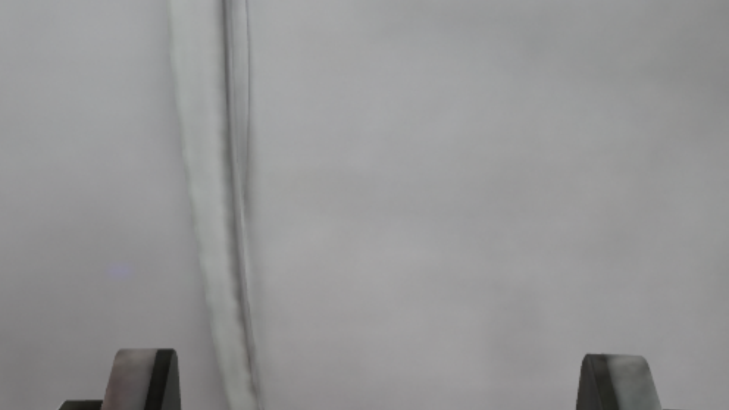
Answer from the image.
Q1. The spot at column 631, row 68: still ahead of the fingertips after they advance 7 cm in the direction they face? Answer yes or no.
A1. Yes.

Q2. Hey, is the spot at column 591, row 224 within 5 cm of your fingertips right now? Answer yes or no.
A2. No.

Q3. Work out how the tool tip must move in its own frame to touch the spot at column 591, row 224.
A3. Right: 4.7 cm, then down: 4.1 cm, then forward: 9.2 cm.

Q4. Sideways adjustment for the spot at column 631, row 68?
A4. Right: 5.1 cm.

